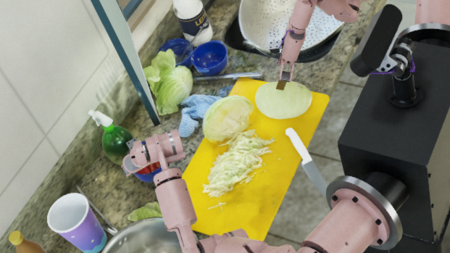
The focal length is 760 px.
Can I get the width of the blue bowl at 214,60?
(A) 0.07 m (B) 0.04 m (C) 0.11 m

C

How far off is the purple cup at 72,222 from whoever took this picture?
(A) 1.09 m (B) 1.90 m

B

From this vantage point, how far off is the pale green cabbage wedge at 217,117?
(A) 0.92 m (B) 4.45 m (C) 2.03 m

C

